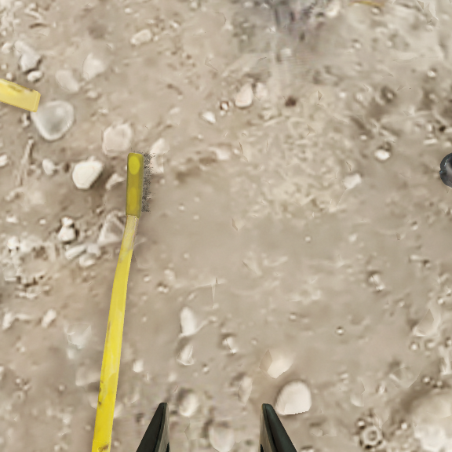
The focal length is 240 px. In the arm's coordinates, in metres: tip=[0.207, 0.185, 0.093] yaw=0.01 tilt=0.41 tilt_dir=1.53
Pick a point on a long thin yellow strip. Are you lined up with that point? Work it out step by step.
Long thin yellow strip: pixel (114, 350)
Spot straight below the gripper: (208, 330)
Error right in the image ≈ -0.069 m
Error up in the image ≈ -0.007 m
Image right, in the arm's axes = (cos(yaw), sin(yaw)) = (cos(0.01), sin(0.01)) = (1.000, 0.010)
Image up, in the arm's axes = (-sin(yaw), cos(yaw)) = (-0.010, 1.000)
Move = error right * image right + error up * image up = -0.069 * (1.000, 0.010) + (-0.007) * (-0.010, 1.000) = (-0.069, -0.008) m
Goal = tip + move = (0.207, 0.185) + (-0.069, -0.008) = (0.138, 0.177) m
Length of the move = sqrt((-0.069)^2 + (-0.008)^2) = 0.069 m
Lined up (within 0.02 m)? 0.069 >= 0.02, so no
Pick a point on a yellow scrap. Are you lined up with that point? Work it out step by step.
Yellow scrap: pixel (2, 90)
Spot straight below the gripper: (208, 330)
Error right in the image ≈ -0.166 m
Error up in the image ≈ 0.193 m
Image right, in the arm's axes = (cos(yaw), sin(yaw)) = (cos(0.01), sin(0.01)) = (1.000, 0.010)
Image up, in the arm's axes = (-sin(yaw), cos(yaw)) = (-0.010, 1.000)
Move = error right * image right + error up * image up = -0.166 * (1.000, 0.010) + 0.193 * (-0.010, 1.000) = (-0.168, 0.191) m
Goal = tip + move = (0.207, 0.185) + (-0.168, 0.191) = (0.039, 0.376) m
Length of the move = sqrt((-0.168)^2 + 0.191^2) = 0.254 m
Lined up (within 0.02 m)? 0.254 >= 0.02, so no
